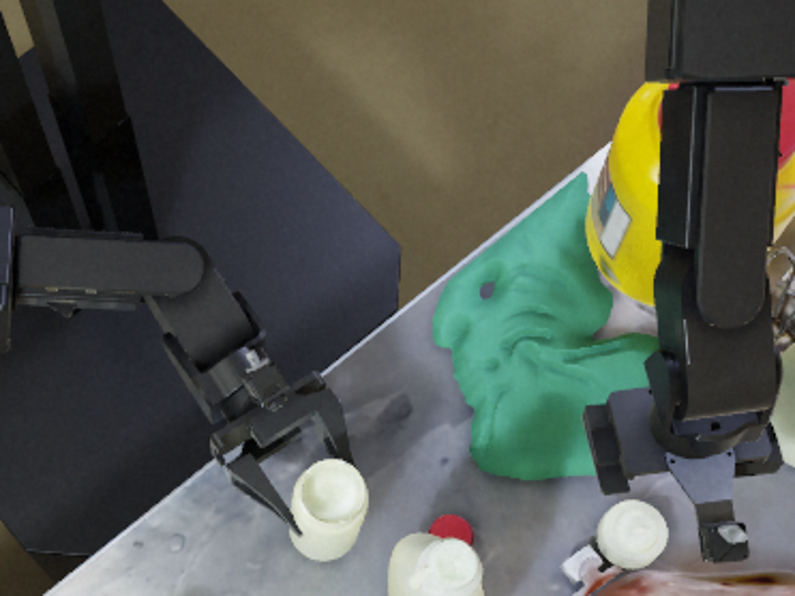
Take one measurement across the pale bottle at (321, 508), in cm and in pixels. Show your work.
Real size ≈ 5.6 cm
Edges: (291, 498), (361, 521)
Size in the image = √((361 − 291)² + (521 − 498)²) = 74 px
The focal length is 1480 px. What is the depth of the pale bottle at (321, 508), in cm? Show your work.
Distance from the camera = focal length × real size ÷ size in the image = 1480 × 5.6 ÷ 74 = 112.0 cm
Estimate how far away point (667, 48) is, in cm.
90.3
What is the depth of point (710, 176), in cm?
91.7
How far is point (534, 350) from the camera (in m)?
1.26
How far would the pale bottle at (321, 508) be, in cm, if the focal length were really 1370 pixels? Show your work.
Distance from the camera = focal length × real size ÷ size in the image = 1370 × 5.6 ÷ 74 = 103.7 cm
